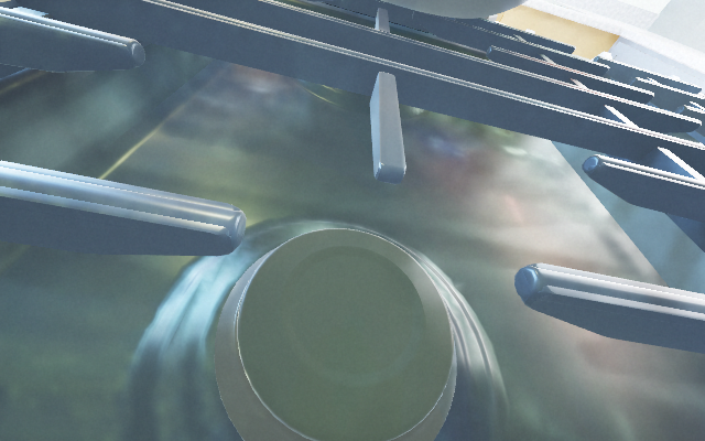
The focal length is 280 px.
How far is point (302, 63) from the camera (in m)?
0.12
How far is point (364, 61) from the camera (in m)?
0.12
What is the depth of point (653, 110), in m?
0.17
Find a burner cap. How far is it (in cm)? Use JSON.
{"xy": [303, 352], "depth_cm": 6.1}
